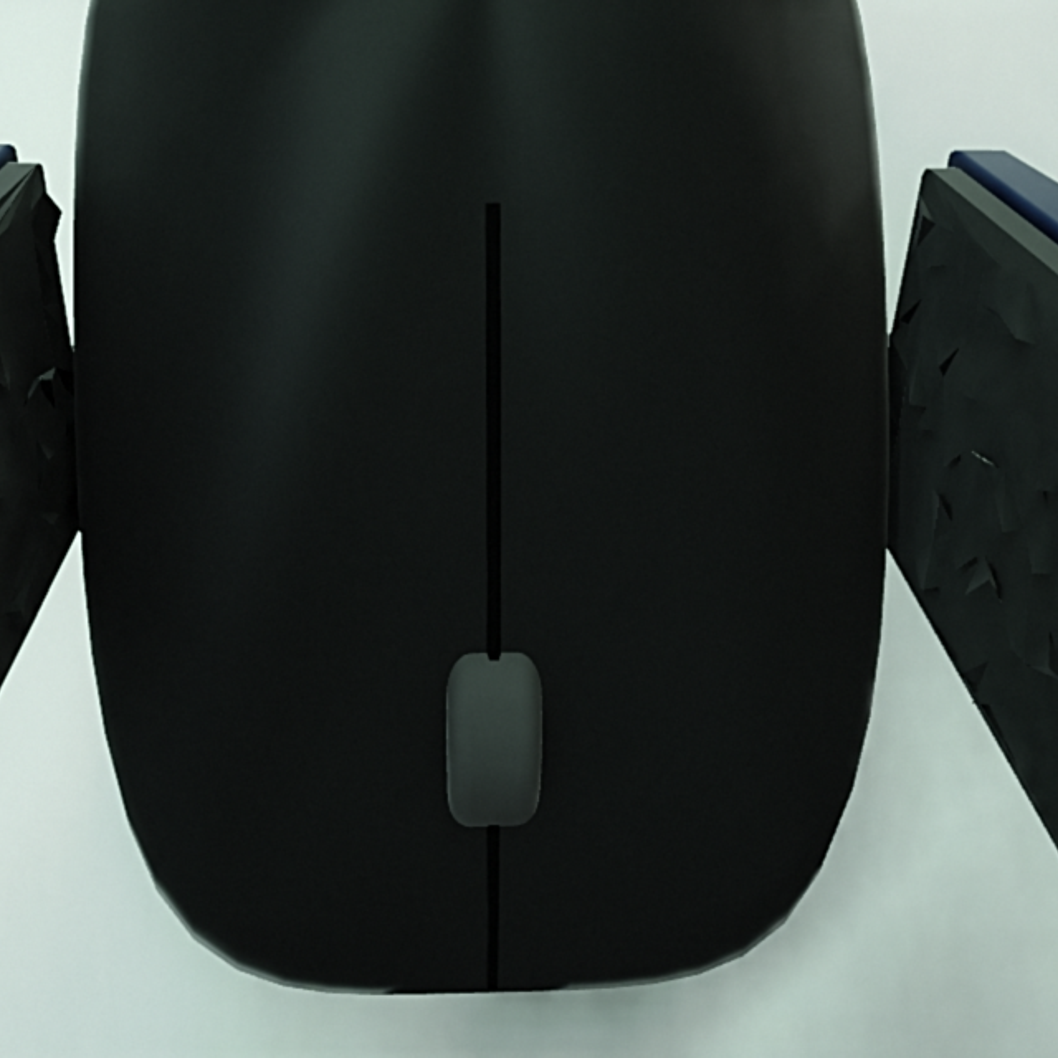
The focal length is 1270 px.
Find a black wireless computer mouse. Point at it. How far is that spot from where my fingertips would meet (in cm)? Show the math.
Where the fingertips would meet: at (481, 341), depth ≈ 9.0 cm
Black wireless computer mouse: at (407, 437), depth ≈ 7.4 cm
Ahead = object depth - fingertip depth = 7.4 - 9.0 = -1.6 cm
Right of the fingertips ≈ -0.5 cm
Down from the fingertips ≈ 0.8 cm
Total distance = sqrt(ahead^2 + right^2 + down^2) = sqrt((-1.6)^2 + (-0.5)^2 + 0.8^2) = 1.9 cm
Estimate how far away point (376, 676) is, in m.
0.08
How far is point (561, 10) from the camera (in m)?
0.07
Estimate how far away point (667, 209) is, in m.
0.07
